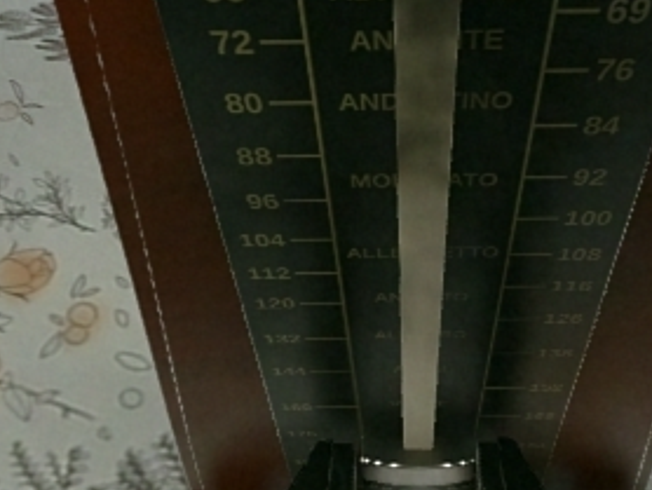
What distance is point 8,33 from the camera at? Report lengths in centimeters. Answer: 28.9 centimetres
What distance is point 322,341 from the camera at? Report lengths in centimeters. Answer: 8.0 centimetres
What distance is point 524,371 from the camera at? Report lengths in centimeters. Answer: 8.3 centimetres
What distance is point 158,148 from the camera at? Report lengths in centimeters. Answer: 6.0 centimetres
